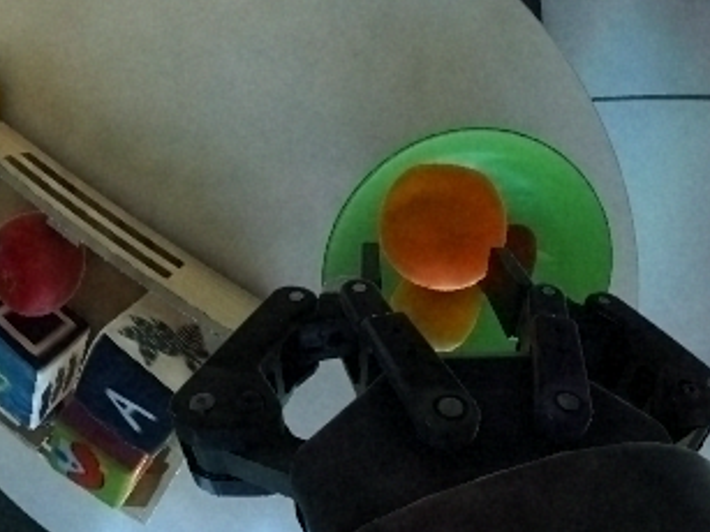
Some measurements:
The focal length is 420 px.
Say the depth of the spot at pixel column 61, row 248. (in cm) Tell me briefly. I'd estimate 24.0 cm.
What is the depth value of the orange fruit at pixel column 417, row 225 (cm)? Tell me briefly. Maybe 19.5 cm.
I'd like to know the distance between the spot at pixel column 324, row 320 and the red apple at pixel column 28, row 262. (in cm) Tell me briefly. I get 22.9 cm.
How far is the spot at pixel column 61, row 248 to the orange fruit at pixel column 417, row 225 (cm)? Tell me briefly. Roughly 23.8 cm.
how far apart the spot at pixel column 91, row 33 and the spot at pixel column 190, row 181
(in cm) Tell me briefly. ~14.6 cm
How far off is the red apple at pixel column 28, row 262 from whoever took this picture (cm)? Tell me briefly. I'd estimate 21.6 cm.
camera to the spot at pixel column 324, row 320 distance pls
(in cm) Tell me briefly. I'd say 11.9 cm.
